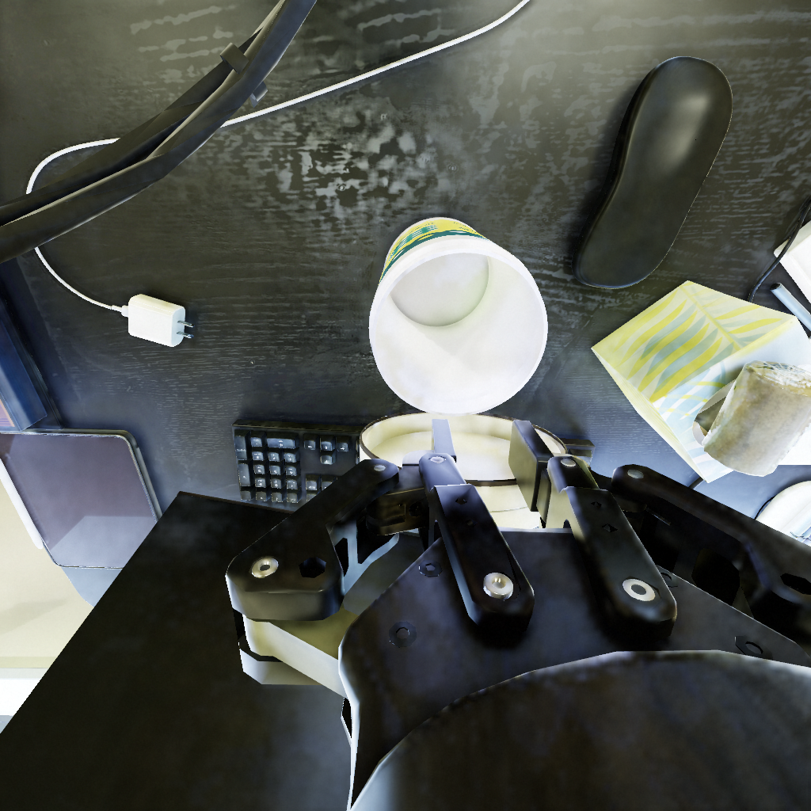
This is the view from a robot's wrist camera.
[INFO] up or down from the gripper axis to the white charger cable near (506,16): up
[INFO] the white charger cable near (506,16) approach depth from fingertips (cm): 22.5
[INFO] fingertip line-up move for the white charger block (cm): left: 28.1, then up: 1.6
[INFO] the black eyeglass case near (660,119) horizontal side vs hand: right
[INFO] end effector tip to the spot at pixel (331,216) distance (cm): 29.6
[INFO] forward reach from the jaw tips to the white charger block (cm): 23.6
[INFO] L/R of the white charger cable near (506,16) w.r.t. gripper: right
